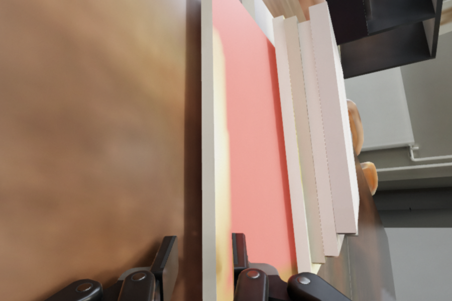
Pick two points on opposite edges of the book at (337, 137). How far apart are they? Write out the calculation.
Real size ≈ 21.3 cm
Edges: (321, 3), (350, 234)
Apparent size = √((350 - 321)² + (234 - 3)²) = 233 px
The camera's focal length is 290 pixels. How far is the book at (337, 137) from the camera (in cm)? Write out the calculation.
Depth = focal length · real size / apparent size = 290 · 21.3 / 233 = 26.5 cm
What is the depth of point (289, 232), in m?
0.28
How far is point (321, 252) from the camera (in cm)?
25.9
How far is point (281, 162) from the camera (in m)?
0.28
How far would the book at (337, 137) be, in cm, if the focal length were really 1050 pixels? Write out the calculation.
Depth = focal length · real size / apparent size = 1050 · 21.3 / 233 = 96.0 cm
